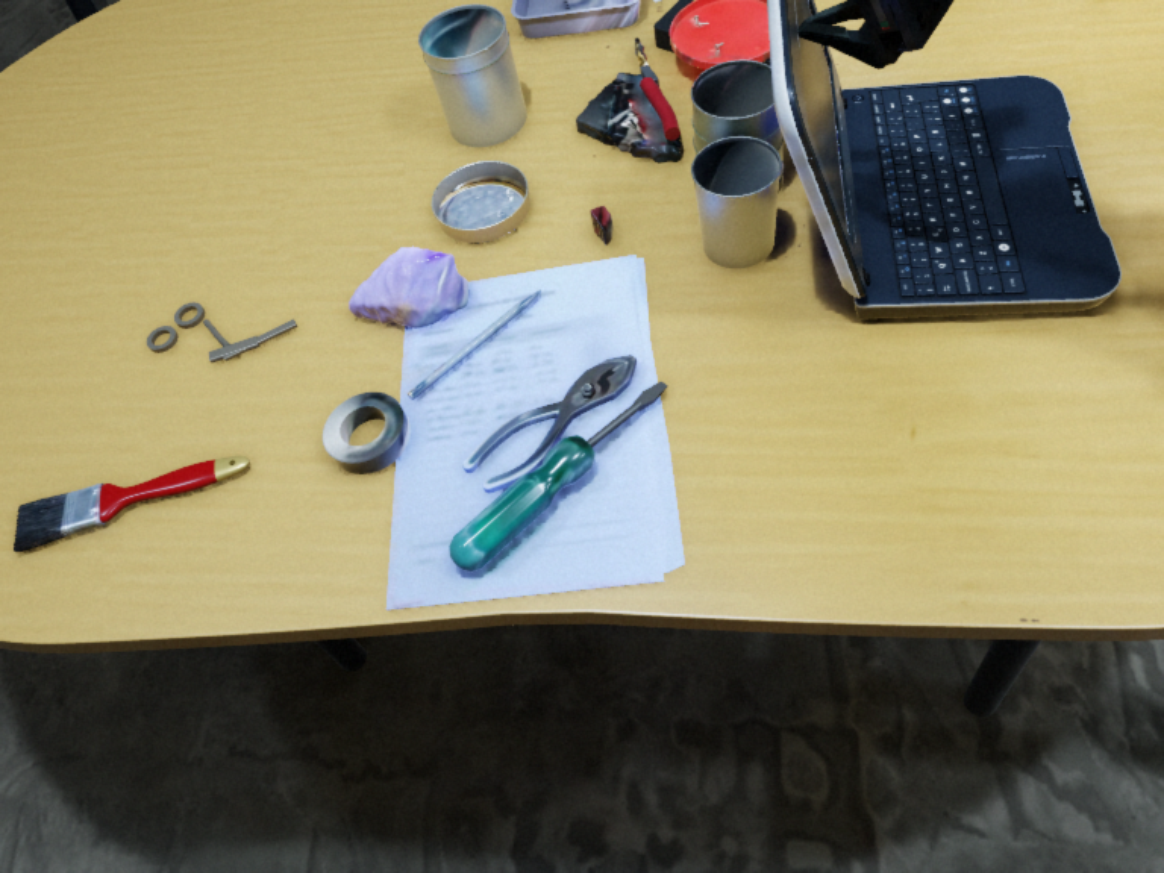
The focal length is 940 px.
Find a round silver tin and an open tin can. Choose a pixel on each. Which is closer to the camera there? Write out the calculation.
Round silver tin: pixel (472, 214), depth ≈ 89.1 cm
Open tin can: pixel (731, 241), depth ≈ 77.5 cm
Depths: 77.5 < 89.1
Answer: open tin can
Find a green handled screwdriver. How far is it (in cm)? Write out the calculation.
Position in the image: (532, 500)
Edges: (455, 563), (653, 385)
Size in the image = √((653 - 455)² + (563 - 385)²) = 266 px
Actual size ≈ 20.9 cm
Distance = focal length × actual size / size in the image = 940 × 20.9 / 266 = 73.9 cm
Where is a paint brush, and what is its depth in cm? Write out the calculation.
Position in the image: (70, 520)
Edges: (15, 530), (238, 456)
Size in the image = √((238 - 15)² + (530 - 456)²) = 235 px
Actual size ≈ 18.7 cm
Distance = focal length × actual size / size in the image = 940 × 18.7 / 235 = 74.8 cm
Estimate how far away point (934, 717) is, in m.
1.298
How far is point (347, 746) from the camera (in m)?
1.407
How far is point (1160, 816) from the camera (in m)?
1.190
